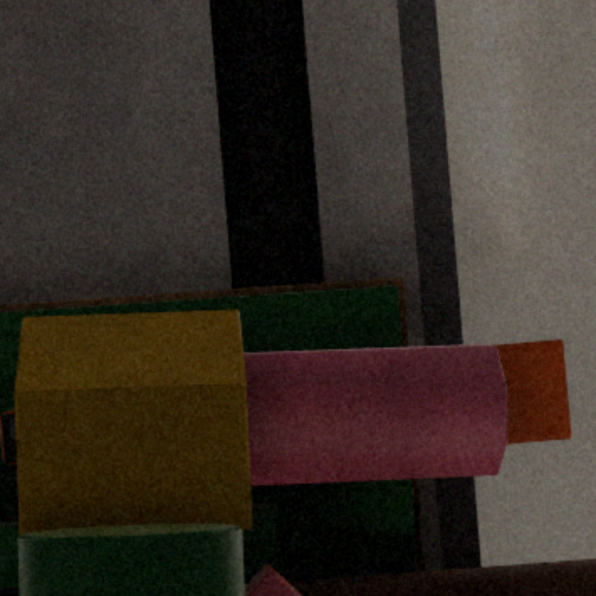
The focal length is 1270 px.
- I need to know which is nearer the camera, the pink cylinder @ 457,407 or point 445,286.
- The pink cylinder @ 457,407, I think.
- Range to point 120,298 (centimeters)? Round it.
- Around 21 centimeters.
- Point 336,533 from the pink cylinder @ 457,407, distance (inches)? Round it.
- 2 inches
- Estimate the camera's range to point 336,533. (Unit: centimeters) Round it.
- Approximately 19 centimeters.
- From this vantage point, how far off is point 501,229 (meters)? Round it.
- Around 0.31 meters.
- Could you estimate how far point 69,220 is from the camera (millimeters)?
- About 225 millimeters.
